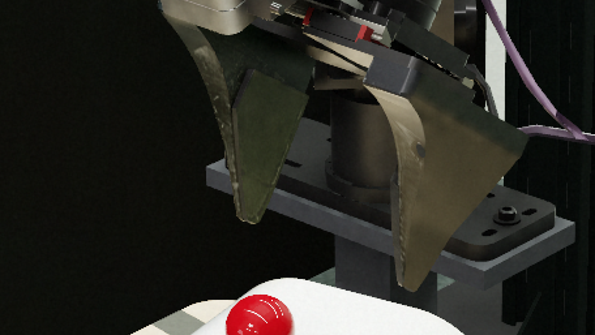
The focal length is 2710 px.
Query: What's the range from the camera to the surface at (136, 74) in cm?
Result: 247 cm.
Query: Which is further off, the surface at (527, 197) or the surface at (517, 97)?
Result: The surface at (517, 97).
Query: depth from camera for the surface at (183, 192)
Measure in cm.
Result: 255 cm.
Query: How far is the surface at (538, 93) from me, looking through this camera in cm?
Result: 148 cm.
Query: The surface at (140, 194) from the surface at (136, 74), distance in cm?
Result: 12 cm.
